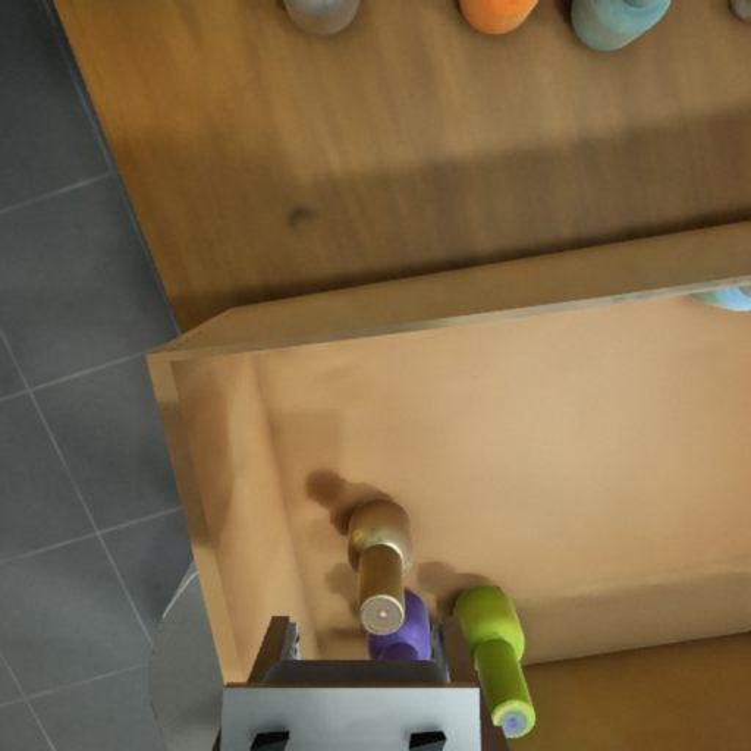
<question>How far do I need to slide sideways to line up with the spot at x=710, y=301?</question>
<answer>right: 14.8 centimetres</answer>
<question>Is the light blue nail polish bottle at x=602, y=21 left or right of the gripper, and by how much?</question>
<answer>right: 9.0 centimetres</answer>
<question>How much reach is still needed along the approach axis to get level with the gold nail polish bottle at x=370, y=514?</question>
<answer>about 13.6 centimetres</answer>
<question>how much left or right till im lined up with the spot at x=694, y=539</question>
<answer>right: 16.6 centimetres</answer>
